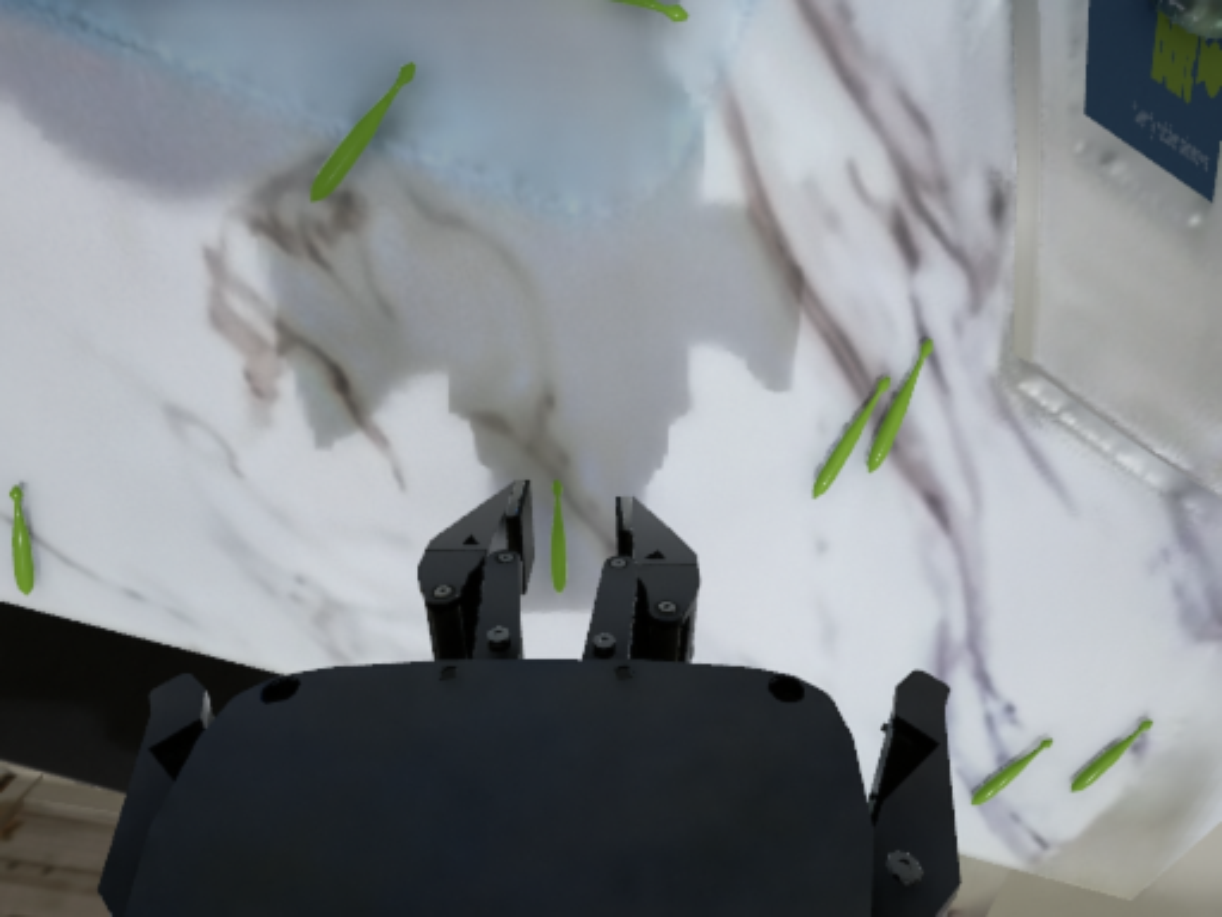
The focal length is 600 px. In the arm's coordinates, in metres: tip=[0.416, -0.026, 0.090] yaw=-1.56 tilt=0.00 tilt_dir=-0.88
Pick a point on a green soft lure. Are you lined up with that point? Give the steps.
Green soft lure: at (559, 576)
Spot straight below the gripper: (577, 491)
Error right in the picture ≈ -0.007 m
Error up in the picture ≈ -0.031 m
Picture right, in the arm's axes = (cos(yaw), sin(yaw)) = (cos(-1.56), sin(-1.56)) = (0.011, -1.000)
Picture up, in the arm's axes = (-sin(yaw), cos(yaw)) = (1.000, 0.011)
Move = error right × picture right + error up × picture up = -0.007 × (0.011, -1.000) + (-0.031) × (1.000, 0.011) = (-0.031, 0.007) m
Target = tip + move = (0.416, -0.026) + (-0.031, 0.007) = (0.385, -0.019) m
Distance to move = √((-0.031)² + 0.007²) = 0.032 m
Lined up (within 0.02 m)? 0.032 ≥ 0.02, so no
